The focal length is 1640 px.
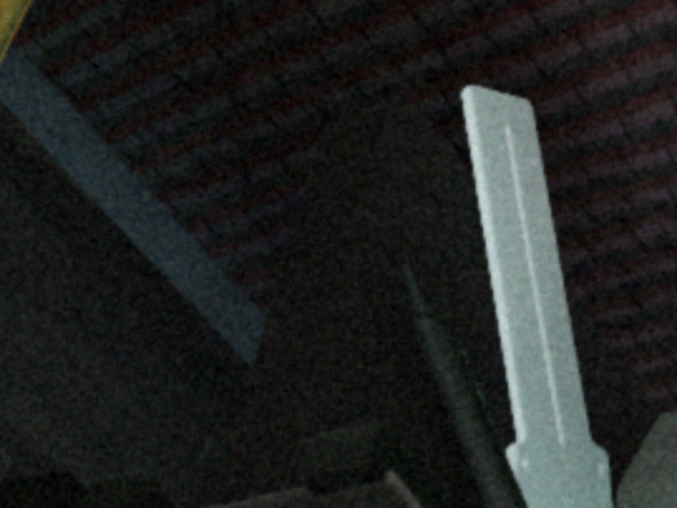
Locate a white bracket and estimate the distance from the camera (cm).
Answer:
(509,192), 53.0 cm

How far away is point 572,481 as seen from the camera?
514 millimetres

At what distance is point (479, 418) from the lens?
1.531 feet

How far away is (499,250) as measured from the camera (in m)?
0.514

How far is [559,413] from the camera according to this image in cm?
51.9

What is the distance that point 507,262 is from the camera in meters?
0.516

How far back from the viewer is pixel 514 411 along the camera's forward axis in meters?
0.502

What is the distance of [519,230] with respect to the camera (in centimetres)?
52.9
